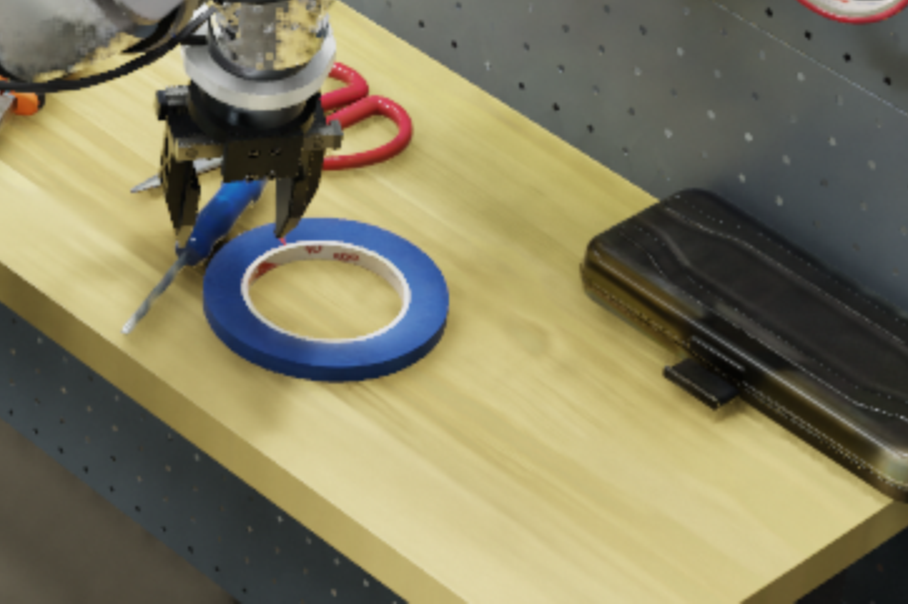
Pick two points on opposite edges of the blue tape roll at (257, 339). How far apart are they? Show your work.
Real size ≈ 12.1 cm
Edges: (203, 300), (448, 300)
Size in the image = 448 - 203 = 245 px
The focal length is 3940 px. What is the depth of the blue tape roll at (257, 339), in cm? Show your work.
Distance from the camera = focal length · real size / size in the image = 3940 · 12.1 / 245 = 194.6 cm
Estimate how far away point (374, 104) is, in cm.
207.4
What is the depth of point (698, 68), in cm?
198.0
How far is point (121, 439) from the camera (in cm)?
249.2
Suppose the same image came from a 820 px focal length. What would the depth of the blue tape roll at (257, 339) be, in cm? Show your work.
Distance from the camera = focal length · real size / size in the image = 820 · 12.1 / 245 = 40.5 cm
